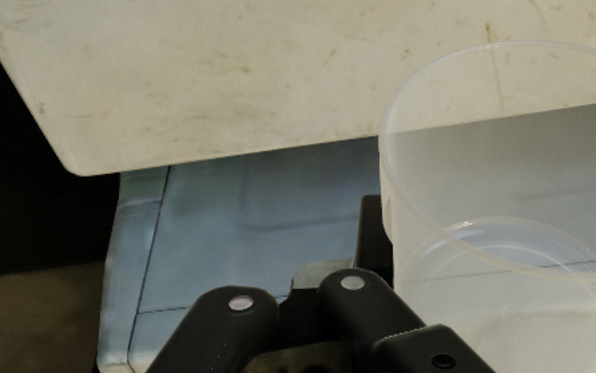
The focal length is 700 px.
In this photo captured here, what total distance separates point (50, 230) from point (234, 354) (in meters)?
1.881

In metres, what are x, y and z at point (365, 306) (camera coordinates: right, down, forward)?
(0.011, 0.019, 0.112)

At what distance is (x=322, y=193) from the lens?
0.558m

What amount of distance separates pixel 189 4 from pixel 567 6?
20.9cm

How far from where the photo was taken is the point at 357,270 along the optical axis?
0.401 ft

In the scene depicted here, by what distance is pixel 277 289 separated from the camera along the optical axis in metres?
0.496

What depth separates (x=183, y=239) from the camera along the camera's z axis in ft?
1.800

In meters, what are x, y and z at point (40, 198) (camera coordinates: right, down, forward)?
(-0.625, 0.029, 1.800)

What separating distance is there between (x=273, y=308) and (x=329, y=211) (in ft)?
1.405

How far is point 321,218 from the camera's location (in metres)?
0.539

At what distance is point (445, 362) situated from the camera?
9.2 cm

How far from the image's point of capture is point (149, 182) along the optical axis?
60.5cm

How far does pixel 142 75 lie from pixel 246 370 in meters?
0.330

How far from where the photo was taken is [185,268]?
527mm

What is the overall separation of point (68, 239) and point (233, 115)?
1574 millimetres

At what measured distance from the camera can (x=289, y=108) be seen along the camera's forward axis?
0.435 m

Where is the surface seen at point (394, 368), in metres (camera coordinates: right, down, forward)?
(0.013, 0.024, 0.093)

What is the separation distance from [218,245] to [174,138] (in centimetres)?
11.4
